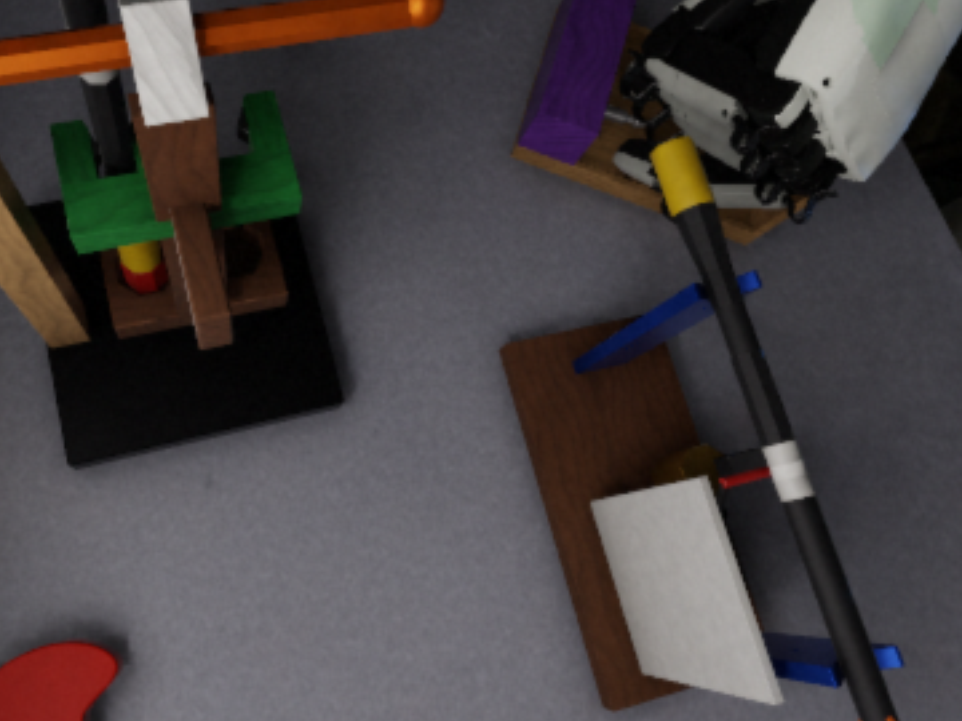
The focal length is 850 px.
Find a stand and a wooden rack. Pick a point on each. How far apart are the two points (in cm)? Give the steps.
Stand: at (677, 580), depth ≈ 34.7 cm
Wooden rack: at (185, 172), depth ≈ 25.5 cm
Difference across the image ≈ 23.6 cm
Depth difference = 34.7 − 25.5 = 9.2 cm
Straight-line distance = √(difference across the image² + depth difference²) = √(23.6² + 9.2²) = 25.3 cm
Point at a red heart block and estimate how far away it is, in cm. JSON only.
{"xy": [28, 695], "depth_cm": 35.3}
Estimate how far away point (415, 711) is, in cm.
39.1
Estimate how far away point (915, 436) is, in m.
0.464
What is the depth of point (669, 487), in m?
0.338
